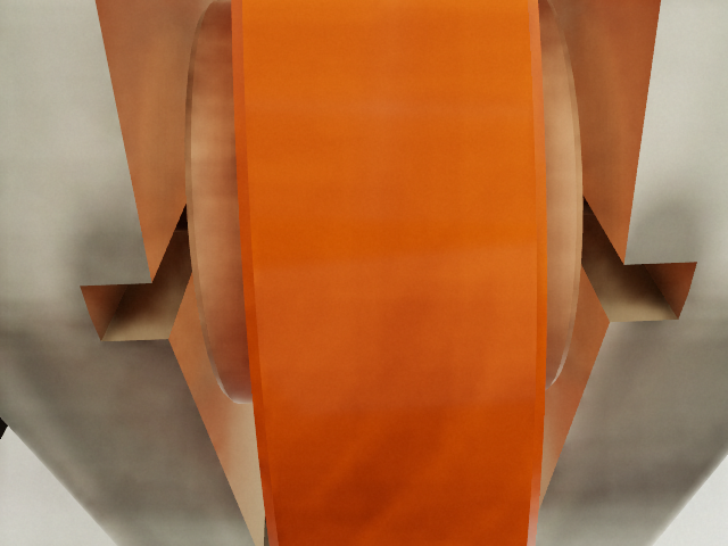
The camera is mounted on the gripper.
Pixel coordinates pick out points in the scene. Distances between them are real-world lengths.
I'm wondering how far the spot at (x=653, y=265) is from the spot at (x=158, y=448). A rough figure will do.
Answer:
I'd say 3 centimeters.
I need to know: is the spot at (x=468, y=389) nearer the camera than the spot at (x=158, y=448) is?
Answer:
yep
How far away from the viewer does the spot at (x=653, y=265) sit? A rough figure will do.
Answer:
Looks like 5 centimeters.
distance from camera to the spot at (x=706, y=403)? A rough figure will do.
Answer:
Roughly 5 centimeters.
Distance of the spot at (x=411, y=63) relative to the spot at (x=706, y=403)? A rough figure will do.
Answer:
Roughly 4 centimeters.
